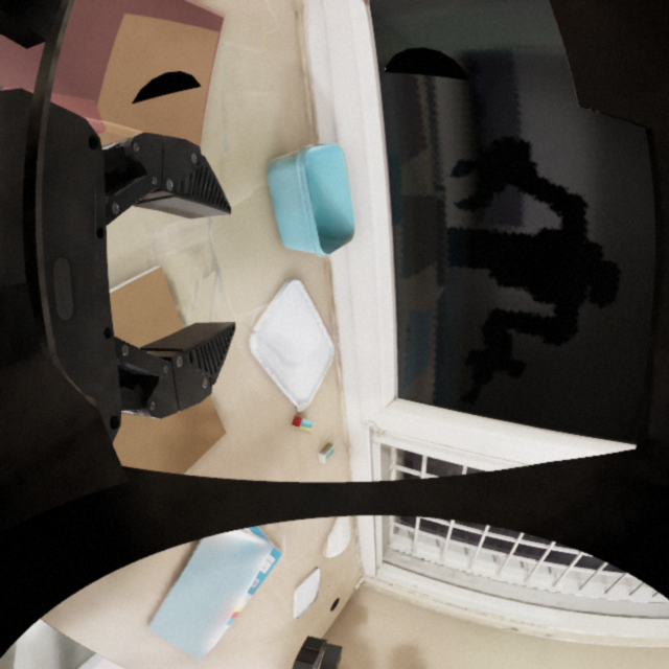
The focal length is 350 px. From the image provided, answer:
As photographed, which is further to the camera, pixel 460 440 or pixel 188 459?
pixel 460 440

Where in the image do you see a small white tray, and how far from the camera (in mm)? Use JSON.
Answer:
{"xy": [306, 593], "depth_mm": 639}

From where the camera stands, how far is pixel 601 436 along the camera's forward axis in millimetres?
419

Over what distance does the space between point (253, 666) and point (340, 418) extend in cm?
60.5

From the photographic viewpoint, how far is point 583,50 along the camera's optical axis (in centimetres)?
1.5

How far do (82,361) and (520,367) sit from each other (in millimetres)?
515

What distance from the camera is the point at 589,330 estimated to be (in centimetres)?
38.1

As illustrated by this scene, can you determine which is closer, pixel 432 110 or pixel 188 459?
pixel 188 459

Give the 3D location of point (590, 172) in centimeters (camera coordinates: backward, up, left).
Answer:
(-30.3, 19.2, -30.3)

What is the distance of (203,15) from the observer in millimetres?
238

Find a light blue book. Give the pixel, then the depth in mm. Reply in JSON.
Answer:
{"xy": [222, 576], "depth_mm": 393}

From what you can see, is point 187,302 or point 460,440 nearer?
point 187,302

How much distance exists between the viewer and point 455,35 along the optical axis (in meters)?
0.30

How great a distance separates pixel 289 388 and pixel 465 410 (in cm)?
29.0

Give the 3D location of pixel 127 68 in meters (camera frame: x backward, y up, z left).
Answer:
(-0.200, 0.230, 0.179)

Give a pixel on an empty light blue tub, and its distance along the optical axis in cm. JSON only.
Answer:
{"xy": [306, 223], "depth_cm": 38.3}

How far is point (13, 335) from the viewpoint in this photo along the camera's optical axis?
0.058 feet

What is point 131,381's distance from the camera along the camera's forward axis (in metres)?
0.12

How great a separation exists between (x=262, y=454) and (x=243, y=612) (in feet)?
1.04

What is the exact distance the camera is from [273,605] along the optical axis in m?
0.53

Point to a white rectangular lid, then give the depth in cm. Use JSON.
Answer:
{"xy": [282, 339], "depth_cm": 46.0}
